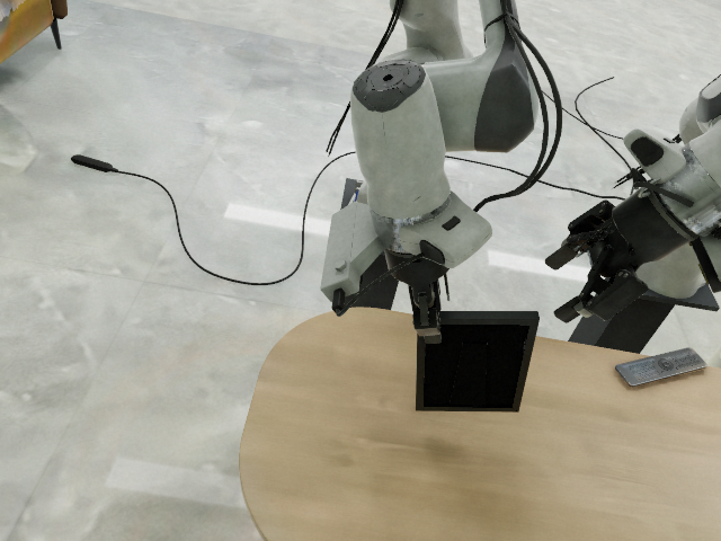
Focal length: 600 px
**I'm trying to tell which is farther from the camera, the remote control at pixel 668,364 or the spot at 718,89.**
The remote control at pixel 668,364.

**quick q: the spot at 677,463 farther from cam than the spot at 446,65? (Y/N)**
Y.

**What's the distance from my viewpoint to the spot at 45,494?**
Approximately 1186 millimeters.

